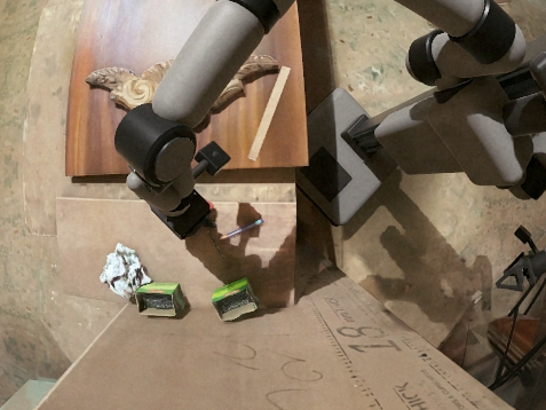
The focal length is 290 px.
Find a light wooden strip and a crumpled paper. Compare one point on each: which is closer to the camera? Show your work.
Light wooden strip: pixel (259, 134), depth: about 57.1 cm
Crumpled paper: pixel (124, 278), depth: about 51.9 cm
Depths: 51.9 < 57.1
Closer to the camera: crumpled paper
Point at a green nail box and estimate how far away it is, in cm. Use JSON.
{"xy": [175, 286], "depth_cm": 55.5}
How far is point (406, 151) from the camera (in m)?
0.667
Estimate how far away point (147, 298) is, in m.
0.532
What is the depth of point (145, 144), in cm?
23.1
